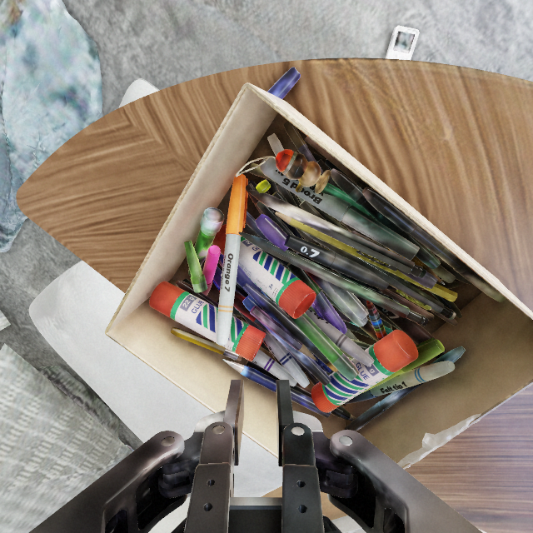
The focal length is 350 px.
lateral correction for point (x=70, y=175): left
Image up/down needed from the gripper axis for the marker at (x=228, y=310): up
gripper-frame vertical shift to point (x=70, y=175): 124 millimeters up
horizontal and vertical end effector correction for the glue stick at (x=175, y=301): 72 millimeters to the left and 18 millimeters up
